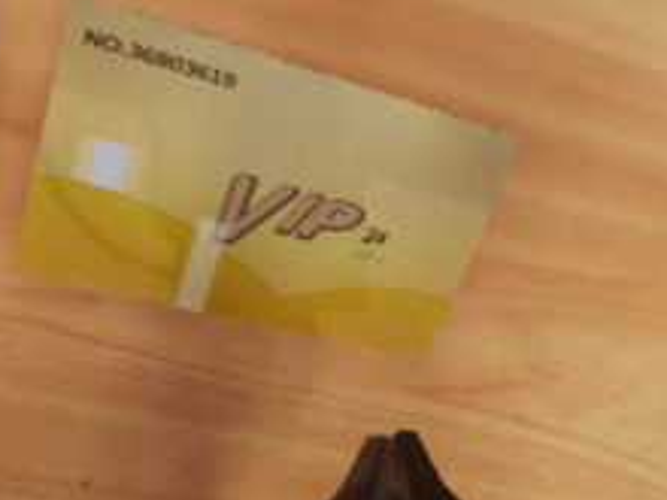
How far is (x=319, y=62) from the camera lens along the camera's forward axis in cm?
14.1

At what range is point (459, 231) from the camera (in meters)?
0.16

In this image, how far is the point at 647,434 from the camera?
192 mm

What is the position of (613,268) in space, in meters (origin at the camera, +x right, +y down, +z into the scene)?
(0.062, 0.004, 0.169)

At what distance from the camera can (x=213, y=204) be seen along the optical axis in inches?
5.90

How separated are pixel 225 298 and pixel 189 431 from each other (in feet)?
0.12

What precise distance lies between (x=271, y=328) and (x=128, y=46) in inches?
2.52

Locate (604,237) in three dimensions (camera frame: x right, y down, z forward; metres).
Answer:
(0.059, -0.003, 0.165)

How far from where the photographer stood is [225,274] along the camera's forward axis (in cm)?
15.7

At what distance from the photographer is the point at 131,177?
0.15m

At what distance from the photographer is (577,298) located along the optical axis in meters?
0.17

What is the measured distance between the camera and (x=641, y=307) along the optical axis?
17.4cm

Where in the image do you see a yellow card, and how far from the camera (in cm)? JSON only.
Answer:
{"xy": [383, 240], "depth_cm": 15.7}
